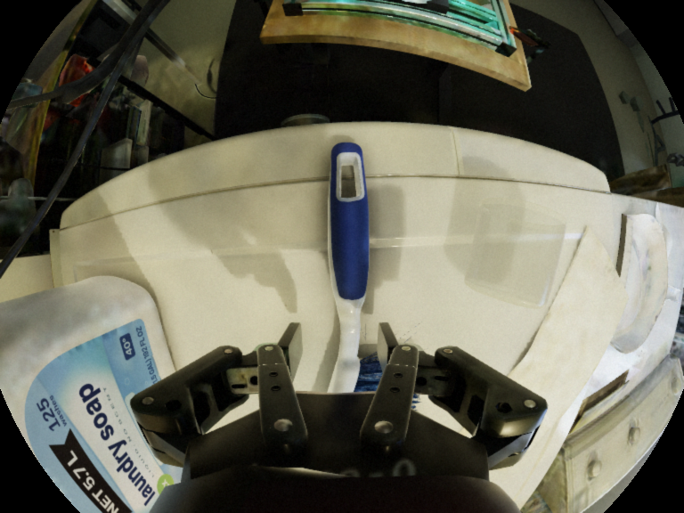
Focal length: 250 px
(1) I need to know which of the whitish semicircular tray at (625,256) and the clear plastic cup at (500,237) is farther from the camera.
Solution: The whitish semicircular tray.
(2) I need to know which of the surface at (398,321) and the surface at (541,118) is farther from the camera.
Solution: The surface at (541,118).
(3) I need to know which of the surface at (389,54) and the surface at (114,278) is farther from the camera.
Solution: The surface at (389,54).
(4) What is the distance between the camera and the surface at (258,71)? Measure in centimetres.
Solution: 111.3 cm.
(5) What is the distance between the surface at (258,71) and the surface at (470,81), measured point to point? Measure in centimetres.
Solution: 122.1 cm.
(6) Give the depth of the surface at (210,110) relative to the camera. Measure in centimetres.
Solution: 114.3 cm.
